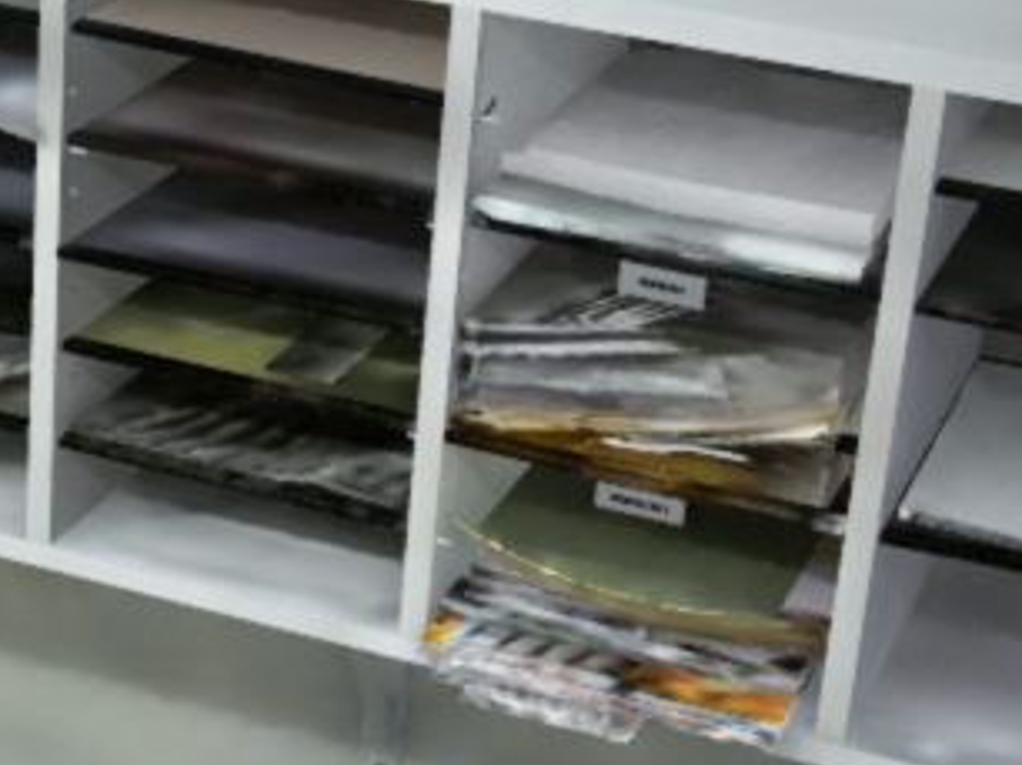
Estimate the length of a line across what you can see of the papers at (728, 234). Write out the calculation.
Real size ≈ 22.3 cm
Edges: (471, 201), (881, 254)
Size in pixels = √((881 - 471)² + (254 - 201)²) = 413 px
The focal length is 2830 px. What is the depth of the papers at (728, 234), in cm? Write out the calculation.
Distance = focal length × real size / size in pixels = 2830 × 22.3 / 413 = 152.8 cm
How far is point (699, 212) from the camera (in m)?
1.539
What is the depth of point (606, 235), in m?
1.530
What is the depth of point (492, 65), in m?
1.535
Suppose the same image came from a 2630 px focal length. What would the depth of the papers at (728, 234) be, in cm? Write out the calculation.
Distance = focal length × real size / size in pixels = 2630 × 22.3 / 413 = 142.0 cm
